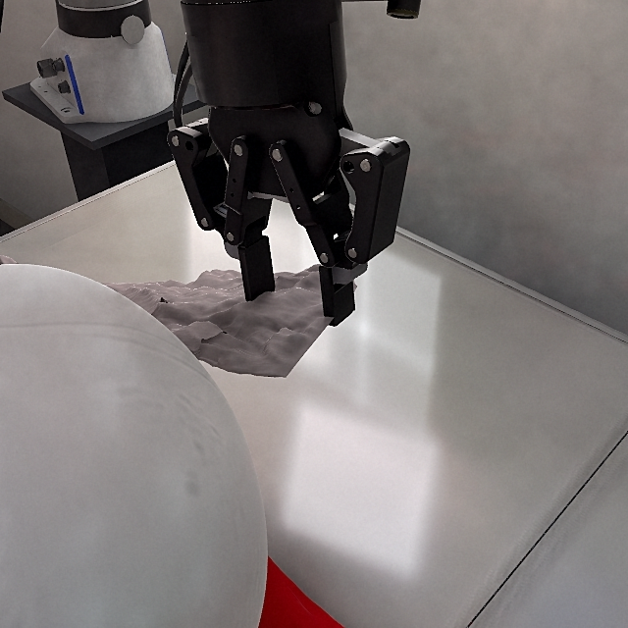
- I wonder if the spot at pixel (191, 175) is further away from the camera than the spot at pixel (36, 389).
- yes
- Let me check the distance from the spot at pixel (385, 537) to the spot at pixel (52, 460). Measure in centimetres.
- about 33.0 cm
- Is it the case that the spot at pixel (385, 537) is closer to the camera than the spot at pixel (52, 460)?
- no
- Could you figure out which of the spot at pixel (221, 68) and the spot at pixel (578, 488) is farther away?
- the spot at pixel (578, 488)
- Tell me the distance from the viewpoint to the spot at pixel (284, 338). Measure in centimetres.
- about 38.0 cm
